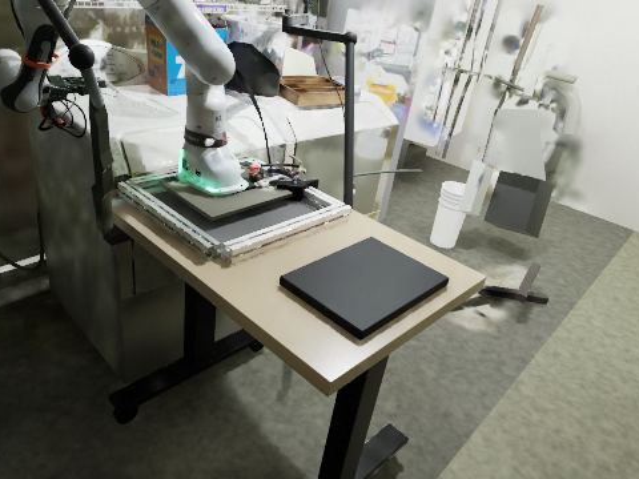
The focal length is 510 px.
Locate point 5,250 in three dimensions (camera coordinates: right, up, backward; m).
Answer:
(-1.406, -0.051, -2.186)

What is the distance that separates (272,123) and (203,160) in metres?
0.58

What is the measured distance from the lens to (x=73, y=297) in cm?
198.8

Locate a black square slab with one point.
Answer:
[357,301]

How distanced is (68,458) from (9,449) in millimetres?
191

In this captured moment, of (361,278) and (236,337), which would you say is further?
(236,337)

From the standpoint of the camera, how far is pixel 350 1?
8.814 ft

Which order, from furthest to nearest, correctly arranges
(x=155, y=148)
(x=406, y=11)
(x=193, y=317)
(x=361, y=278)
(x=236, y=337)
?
(x=406, y=11), (x=236, y=337), (x=193, y=317), (x=155, y=148), (x=361, y=278)

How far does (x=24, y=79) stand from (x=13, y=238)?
1210 millimetres

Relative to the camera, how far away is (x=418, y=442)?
1.85 meters

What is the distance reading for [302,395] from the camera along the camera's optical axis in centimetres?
195.2

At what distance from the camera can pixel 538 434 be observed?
198.0cm

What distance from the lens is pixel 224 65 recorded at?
1.26m

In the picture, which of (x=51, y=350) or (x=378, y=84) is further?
(x=378, y=84)

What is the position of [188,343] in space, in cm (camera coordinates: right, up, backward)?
(-47.4, -37.7, -180.2)

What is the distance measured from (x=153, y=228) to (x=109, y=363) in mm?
871

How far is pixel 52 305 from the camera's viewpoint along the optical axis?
2.17 metres

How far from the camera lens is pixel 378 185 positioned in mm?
2441

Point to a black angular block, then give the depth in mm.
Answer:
[285, 186], 1508 mm
